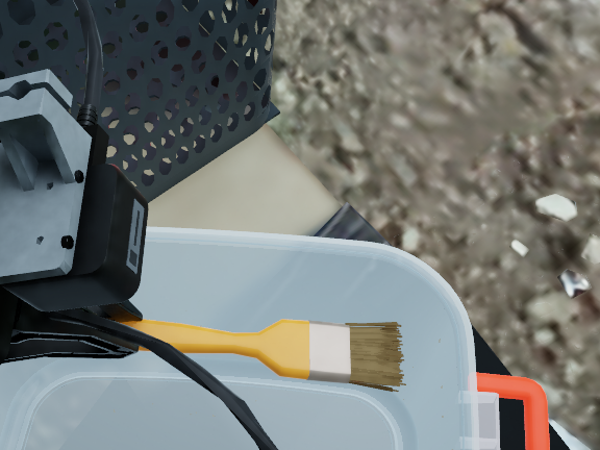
<question>Need depth of the grey plastic laundry basket near [165, 32] from the camera. A rough figure will do.</question>
<answer>~57 centimeters</answer>
<question>What's the depth to the small yellow paint brush near [365, 360]? A rough figure will do.</question>
<answer>~42 centimeters</answer>
<question>Checking: how far is the loose stone near [568, 206] from my camera right now? A rough figure will do.</question>
<answer>~154 centimeters</answer>
<question>depth check: the point at [194, 24] vs the point at [97, 231], which is farther</question>
<answer>the point at [194, 24]</answer>
<question>what depth is the point at [121, 317] at
A rough figure will do.</question>
<answer>~39 centimeters</answer>
<question>Order the point at [240, 410] and the point at [153, 321] by distance to the camera: which is closest?</question>
<answer>the point at [240, 410]</answer>
<question>Along the viewing direction, how far away is the point at [68, 238]? A rough figure will do.</question>
<answer>~28 centimeters</answer>
<question>Tell me the distance from the viewpoint to the point at [53, 164]. A rough figure will do.</question>
<answer>~29 centimeters</answer>
